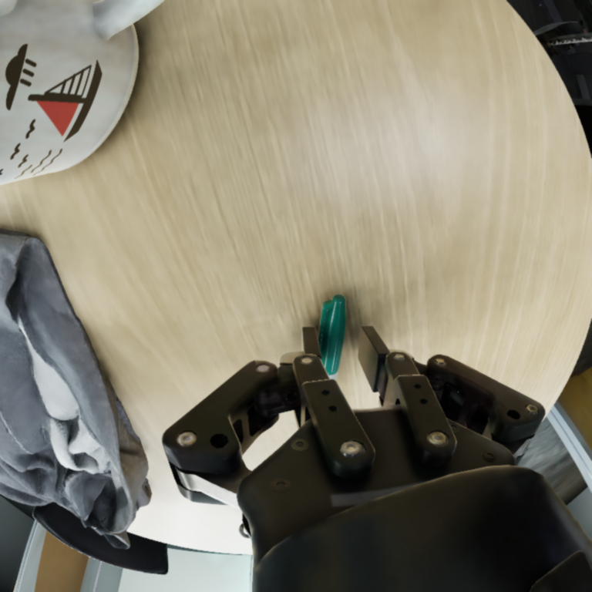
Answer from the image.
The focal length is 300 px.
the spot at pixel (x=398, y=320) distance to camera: 6.8 in
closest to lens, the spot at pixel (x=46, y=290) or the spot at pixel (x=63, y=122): the spot at pixel (x=63, y=122)
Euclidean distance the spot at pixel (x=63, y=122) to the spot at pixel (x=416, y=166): 6.0 in
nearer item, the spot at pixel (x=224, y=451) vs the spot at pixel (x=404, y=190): the spot at pixel (x=224, y=451)
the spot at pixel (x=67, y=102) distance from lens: 2.6 in
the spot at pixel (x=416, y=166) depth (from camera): 5.1 in
